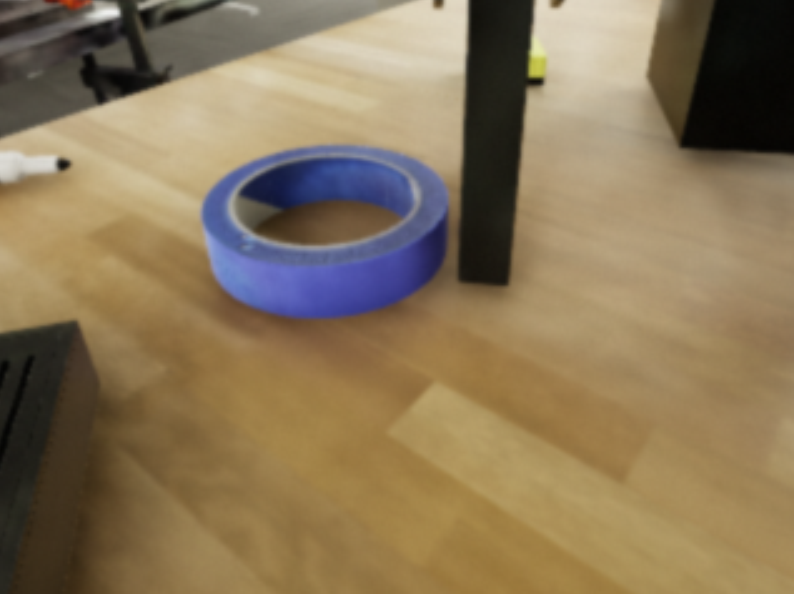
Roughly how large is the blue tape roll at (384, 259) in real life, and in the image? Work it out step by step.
Actual span ≈ 9.5 cm
Edges: (206, 231), (447, 231)
Span in the image = 447 - 206 = 241 px
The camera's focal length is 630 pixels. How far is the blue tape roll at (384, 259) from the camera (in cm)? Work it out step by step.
Distance = focal length × actual span / span in the image = 630 × 9.5 / 241 = 24.8 cm
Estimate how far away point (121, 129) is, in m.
0.40
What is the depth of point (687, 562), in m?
0.16
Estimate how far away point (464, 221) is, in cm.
23.8
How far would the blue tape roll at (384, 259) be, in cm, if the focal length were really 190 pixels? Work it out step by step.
Distance = focal length × actual span / span in the image = 190 × 9.5 / 241 = 7.5 cm
